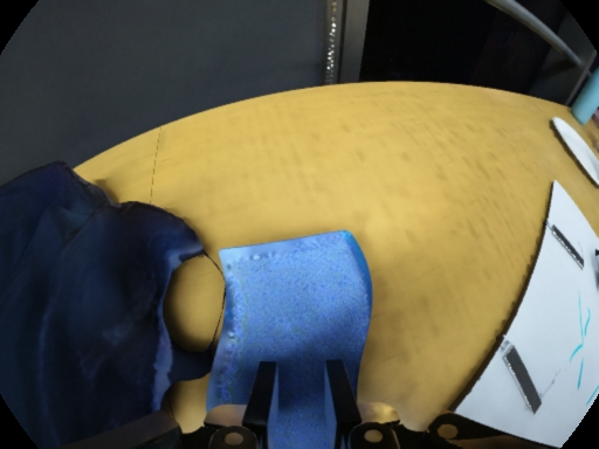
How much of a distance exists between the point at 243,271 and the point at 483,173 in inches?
7.99

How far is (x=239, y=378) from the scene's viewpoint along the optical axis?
0.271 feet

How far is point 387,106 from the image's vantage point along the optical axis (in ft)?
0.646

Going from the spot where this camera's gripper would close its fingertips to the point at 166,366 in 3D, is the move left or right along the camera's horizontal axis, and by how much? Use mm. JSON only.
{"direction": "left", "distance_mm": 61}

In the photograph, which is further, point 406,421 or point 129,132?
point 129,132

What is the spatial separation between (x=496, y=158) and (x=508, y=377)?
19.2 centimetres

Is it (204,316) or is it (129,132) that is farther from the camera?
(129,132)

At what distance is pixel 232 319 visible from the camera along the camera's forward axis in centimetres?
9.5

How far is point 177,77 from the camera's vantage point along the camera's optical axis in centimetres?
19.9

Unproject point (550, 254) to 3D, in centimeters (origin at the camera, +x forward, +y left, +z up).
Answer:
(11.2, -20.2, -2.4)

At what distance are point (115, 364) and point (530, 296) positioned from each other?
24.0 centimetres

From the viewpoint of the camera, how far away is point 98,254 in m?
0.077

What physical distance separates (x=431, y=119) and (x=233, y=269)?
21.7 cm

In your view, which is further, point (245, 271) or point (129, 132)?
point (129, 132)

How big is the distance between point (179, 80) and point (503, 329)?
14.04 inches

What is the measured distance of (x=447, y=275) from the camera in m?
0.119

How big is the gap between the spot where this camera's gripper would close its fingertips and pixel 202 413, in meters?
0.059

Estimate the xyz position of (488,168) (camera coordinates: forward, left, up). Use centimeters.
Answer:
(16.1, -16.9, 5.0)

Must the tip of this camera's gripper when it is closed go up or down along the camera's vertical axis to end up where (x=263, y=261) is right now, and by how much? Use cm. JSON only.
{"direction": "up", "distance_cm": 4.8}

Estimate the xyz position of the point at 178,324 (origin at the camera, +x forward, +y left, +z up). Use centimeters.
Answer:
(10.9, 6.6, -5.4)

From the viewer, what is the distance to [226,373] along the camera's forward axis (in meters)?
0.084

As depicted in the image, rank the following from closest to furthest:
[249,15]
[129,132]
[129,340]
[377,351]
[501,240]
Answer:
1. [129,340]
2. [377,351]
3. [501,240]
4. [249,15]
5. [129,132]

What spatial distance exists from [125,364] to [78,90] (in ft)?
0.914

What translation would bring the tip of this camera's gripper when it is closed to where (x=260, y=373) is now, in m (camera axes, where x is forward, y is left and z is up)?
(-0.010, 0.015, 0.011)

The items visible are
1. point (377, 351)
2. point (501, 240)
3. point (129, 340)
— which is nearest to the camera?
point (129, 340)

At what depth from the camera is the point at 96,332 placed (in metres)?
0.066

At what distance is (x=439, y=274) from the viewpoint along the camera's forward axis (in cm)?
12.0
